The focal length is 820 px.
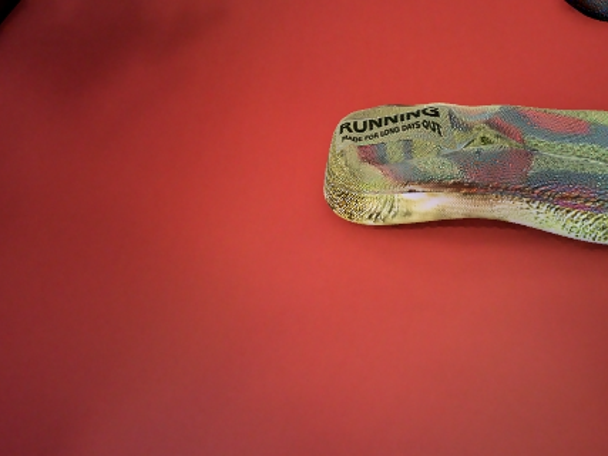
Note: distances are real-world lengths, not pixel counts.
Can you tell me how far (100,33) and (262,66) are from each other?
0.526 feet

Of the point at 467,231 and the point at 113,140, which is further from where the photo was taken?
the point at 113,140

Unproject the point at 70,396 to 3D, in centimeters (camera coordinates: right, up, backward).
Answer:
(-13.3, -9.6, -46.8)

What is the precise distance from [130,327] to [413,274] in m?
0.171

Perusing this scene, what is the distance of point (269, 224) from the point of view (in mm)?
520

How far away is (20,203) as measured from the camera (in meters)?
0.577

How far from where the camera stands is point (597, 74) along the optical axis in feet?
1.793

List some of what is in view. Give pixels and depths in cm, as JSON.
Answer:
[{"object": "yellow sneaker", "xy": [594, 198], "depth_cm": 43.9}]

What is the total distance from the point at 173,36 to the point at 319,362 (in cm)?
33.6

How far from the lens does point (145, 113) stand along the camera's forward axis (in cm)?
61.2

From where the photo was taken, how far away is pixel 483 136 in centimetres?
47.3

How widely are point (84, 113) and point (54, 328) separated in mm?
195

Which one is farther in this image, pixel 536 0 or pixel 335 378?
pixel 536 0

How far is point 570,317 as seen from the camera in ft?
1.433

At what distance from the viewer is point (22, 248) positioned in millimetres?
549

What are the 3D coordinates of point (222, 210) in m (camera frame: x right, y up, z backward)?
(-0.053, 0.012, -0.535)

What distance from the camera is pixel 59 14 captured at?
71.8 centimetres

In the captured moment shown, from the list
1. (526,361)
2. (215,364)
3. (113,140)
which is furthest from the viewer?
(113,140)
